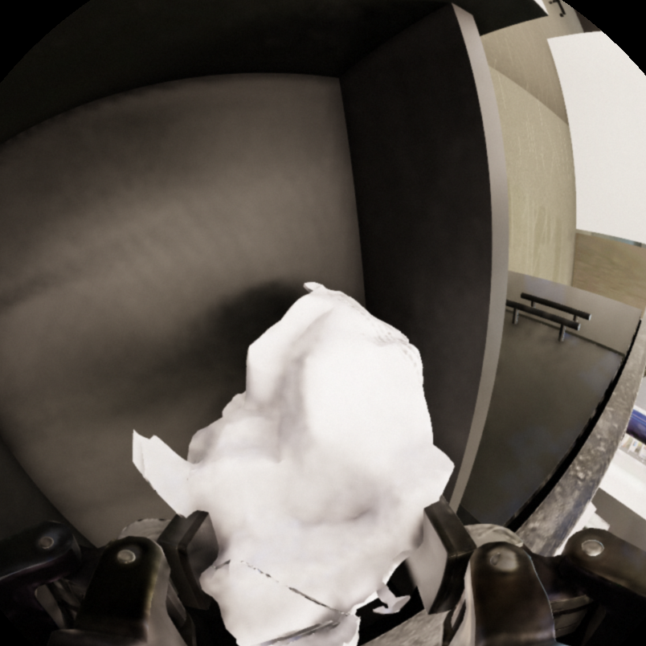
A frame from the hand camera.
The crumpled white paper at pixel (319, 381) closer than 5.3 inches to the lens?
Yes
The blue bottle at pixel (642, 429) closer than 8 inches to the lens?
No
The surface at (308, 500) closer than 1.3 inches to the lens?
No
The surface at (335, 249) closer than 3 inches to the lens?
No
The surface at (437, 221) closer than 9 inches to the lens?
Yes
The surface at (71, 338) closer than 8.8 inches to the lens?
Yes
